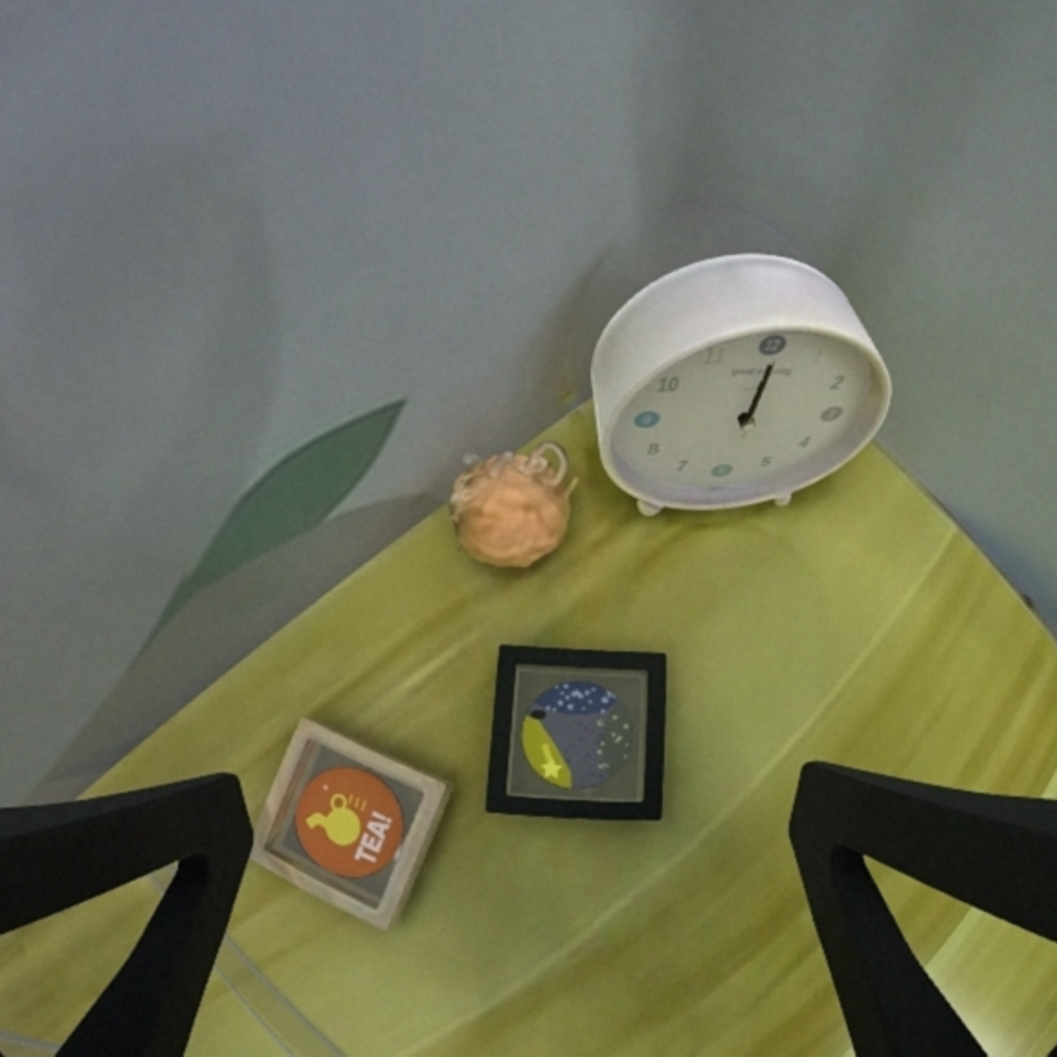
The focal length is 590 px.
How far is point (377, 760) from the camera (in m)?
0.212
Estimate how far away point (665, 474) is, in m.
0.258
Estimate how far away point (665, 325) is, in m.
0.184
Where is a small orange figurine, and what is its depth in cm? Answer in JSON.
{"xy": [505, 490], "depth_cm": 23.5}
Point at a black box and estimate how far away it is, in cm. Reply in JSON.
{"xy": [624, 696], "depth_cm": 22.8}
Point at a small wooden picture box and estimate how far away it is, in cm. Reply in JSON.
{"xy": [331, 857], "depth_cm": 20.1}
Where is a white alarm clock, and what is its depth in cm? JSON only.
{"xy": [778, 338], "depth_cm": 18.3}
